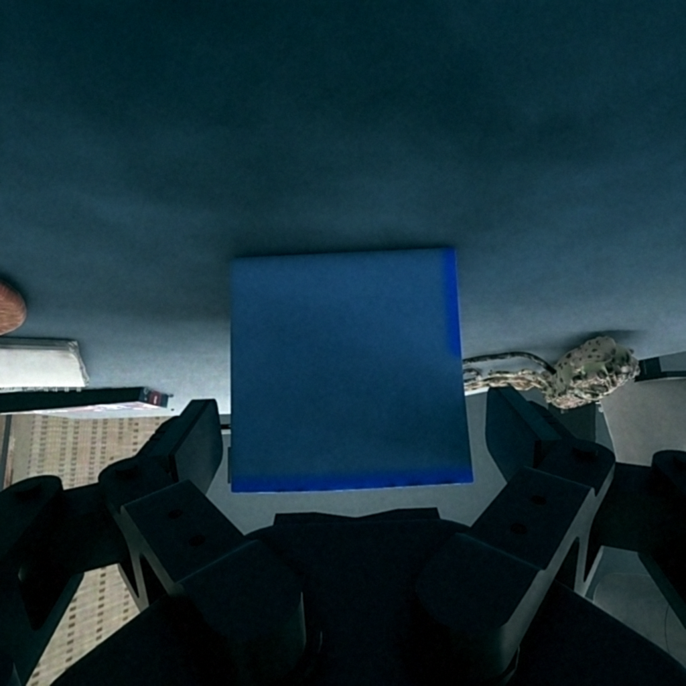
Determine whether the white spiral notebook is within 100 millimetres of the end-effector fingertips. no
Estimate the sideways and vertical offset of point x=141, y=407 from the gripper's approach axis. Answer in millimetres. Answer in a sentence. In the gripper's own frame, pointing the fingers straight at point x=141, y=407 calls for a shift of 229 millimetres left and 151 millimetres down.
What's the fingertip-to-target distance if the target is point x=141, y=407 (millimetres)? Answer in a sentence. That's about 431 millimetres.
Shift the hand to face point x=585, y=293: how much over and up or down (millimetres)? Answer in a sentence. 105 millimetres right and 28 millimetres up should do it.
